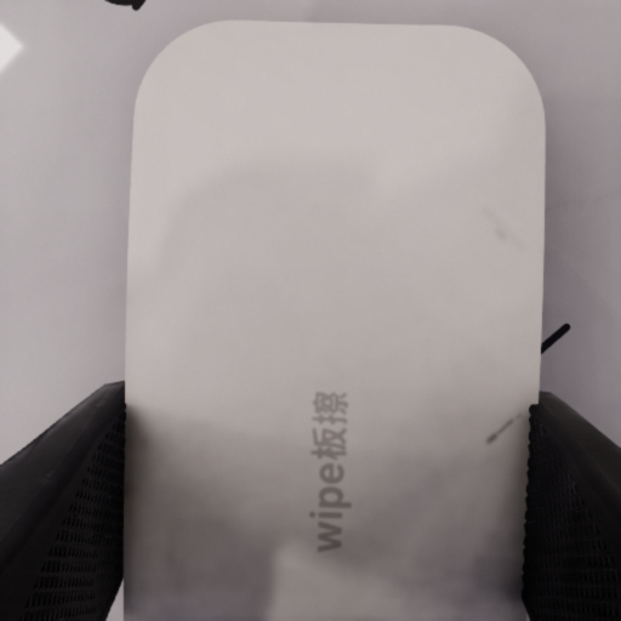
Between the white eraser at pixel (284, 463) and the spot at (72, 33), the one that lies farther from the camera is the spot at (72, 33).
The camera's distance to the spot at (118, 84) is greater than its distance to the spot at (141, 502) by 5.6 centimeters.
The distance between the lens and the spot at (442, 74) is 10.6 centimeters.
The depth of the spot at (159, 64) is 10.7 centimeters.
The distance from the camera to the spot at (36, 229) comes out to 16.5 centimeters.
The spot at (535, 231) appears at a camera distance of 10.5 centimeters.
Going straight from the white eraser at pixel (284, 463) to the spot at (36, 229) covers 9.3 centimeters.
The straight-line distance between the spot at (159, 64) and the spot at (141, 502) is 6.4 centimeters.
